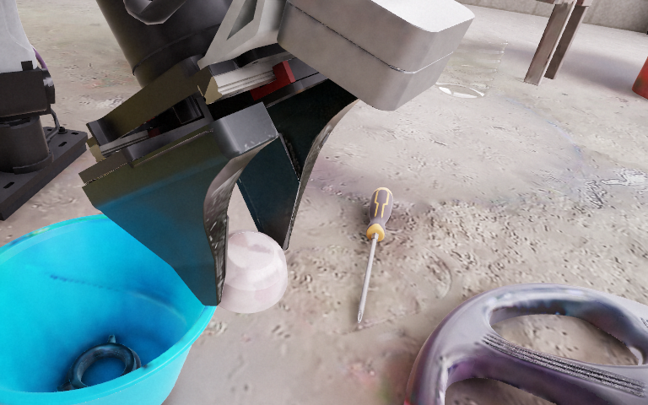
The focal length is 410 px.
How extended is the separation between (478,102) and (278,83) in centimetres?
104.6

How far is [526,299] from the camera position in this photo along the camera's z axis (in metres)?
0.447

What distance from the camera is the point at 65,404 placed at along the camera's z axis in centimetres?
21.2

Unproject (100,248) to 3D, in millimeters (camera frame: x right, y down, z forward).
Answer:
(-185, 38, 338)

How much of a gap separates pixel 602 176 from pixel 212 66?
2.901ft

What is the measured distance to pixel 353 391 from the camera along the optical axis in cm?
35.6

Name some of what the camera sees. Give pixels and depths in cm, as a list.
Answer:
- dark grey ring nut [128, 358]: 33.6 cm

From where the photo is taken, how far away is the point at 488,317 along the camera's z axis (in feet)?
1.355

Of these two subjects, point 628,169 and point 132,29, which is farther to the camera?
point 628,169

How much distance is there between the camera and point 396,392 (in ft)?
1.180

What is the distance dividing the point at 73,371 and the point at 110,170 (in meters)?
0.244

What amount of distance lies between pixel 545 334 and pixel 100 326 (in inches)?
17.41

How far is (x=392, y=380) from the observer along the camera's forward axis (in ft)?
1.210

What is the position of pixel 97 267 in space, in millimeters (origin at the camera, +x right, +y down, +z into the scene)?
(-189, 55, 342)

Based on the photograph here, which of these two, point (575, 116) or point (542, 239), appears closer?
point (542, 239)

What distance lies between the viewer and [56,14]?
1.213 m

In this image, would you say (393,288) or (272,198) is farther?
(393,288)

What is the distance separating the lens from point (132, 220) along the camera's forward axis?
178 mm
